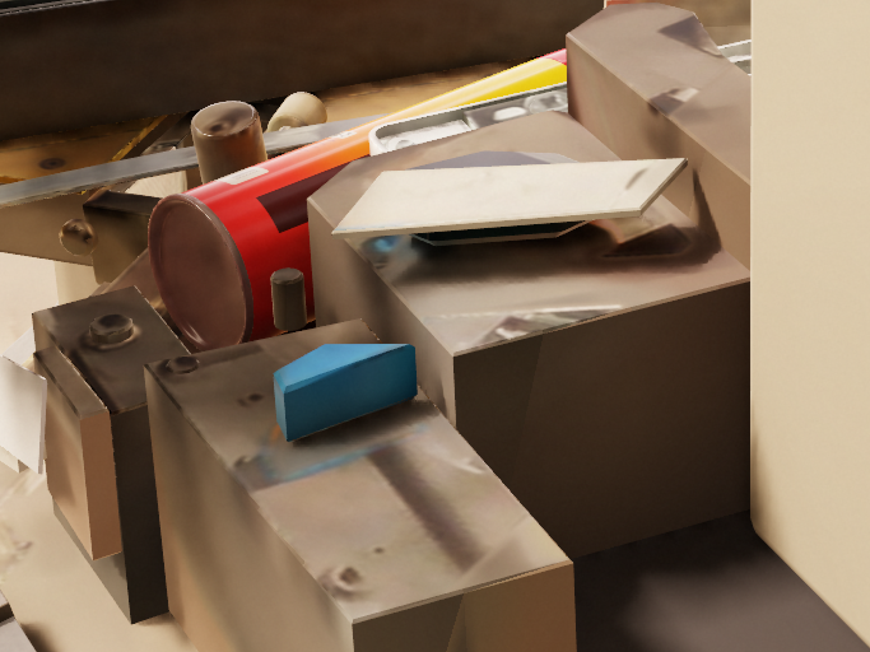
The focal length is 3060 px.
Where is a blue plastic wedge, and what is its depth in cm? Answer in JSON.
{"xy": [347, 387], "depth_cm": 99.9}
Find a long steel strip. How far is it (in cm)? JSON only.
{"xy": [153, 170], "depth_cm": 127.2}
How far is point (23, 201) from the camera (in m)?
1.260
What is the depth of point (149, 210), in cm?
130.7
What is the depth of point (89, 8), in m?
1.339
